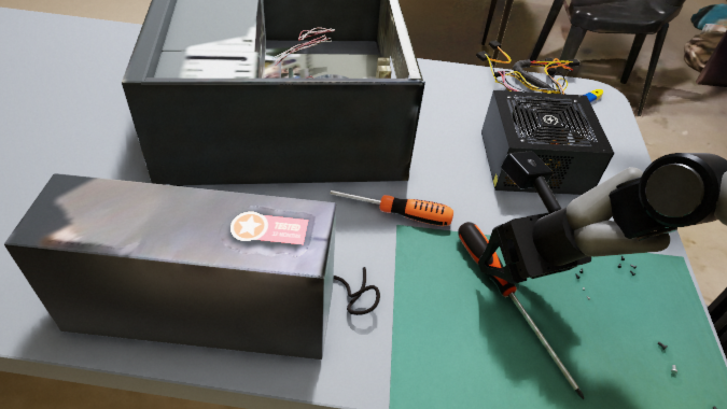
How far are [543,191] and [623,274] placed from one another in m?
0.22

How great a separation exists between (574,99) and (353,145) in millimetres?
365

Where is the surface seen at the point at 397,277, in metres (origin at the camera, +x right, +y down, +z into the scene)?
(0.044, 0.094, 0.689)

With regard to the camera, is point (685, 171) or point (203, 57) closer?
point (685, 171)

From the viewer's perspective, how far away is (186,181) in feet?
2.54

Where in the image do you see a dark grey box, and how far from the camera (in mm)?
(83, 272), 515 mm

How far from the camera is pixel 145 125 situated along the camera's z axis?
69.7 cm

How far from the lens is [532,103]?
852 mm

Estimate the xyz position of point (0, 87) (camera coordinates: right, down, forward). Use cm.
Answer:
(-61.9, -19.9, 91.3)

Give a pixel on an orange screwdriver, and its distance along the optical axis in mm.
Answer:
(424, 214), 739 mm

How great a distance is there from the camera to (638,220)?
1.678 feet

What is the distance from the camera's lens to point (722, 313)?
101.8 cm

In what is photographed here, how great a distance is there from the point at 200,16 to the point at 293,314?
508 millimetres

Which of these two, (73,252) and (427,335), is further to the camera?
(427,335)

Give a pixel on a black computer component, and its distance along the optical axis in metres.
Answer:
[548,112], 0.819 metres

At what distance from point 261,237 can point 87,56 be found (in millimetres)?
702

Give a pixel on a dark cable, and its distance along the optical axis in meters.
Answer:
[358, 294], 0.646 meters

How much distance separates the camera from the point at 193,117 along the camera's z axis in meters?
0.70

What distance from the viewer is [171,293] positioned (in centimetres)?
52.8

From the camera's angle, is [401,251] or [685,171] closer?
[685,171]

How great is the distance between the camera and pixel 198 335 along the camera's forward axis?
583 millimetres
